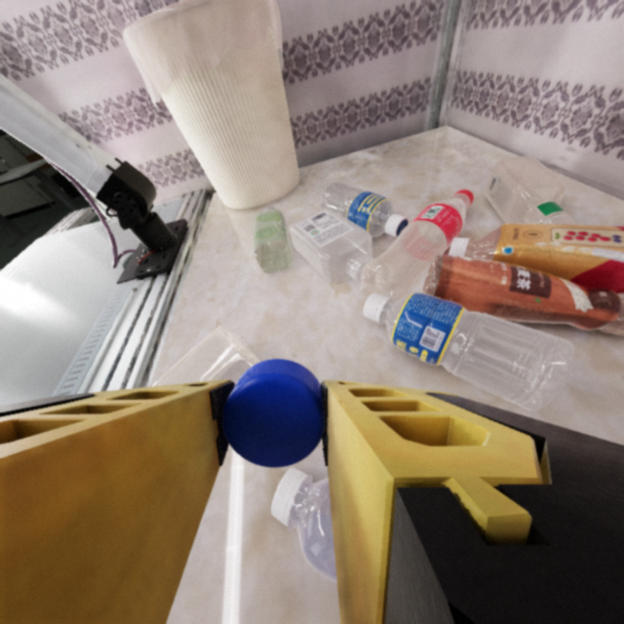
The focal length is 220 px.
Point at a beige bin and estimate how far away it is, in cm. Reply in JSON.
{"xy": [246, 124], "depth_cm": 42.7}
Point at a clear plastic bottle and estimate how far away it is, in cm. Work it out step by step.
Pixel: (333, 235)
Edges: (309, 262), (350, 221)
Apparent size = sqrt((350 - 309)**2 + (262 - 221)**2) = 58 px
Actual size ~ 8.7 cm
Distance from the camera = focal length * actual size / apparent size = 220 * 8.7 / 58 = 33.0 cm
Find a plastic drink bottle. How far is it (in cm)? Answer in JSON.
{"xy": [521, 370], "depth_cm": 16.4}
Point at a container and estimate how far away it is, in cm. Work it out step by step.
Pixel: (153, 49)
Edges: (137, 66), (280, 20)
Apparent size = sqrt((280 - 137)**2 + (66 - 20)**2) = 150 px
Actual size ~ 25.6 cm
Distance from the camera = focal length * actual size / apparent size = 220 * 25.6 / 150 = 37.5 cm
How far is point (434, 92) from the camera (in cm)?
62.4
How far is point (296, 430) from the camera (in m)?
0.064
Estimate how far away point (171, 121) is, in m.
0.587
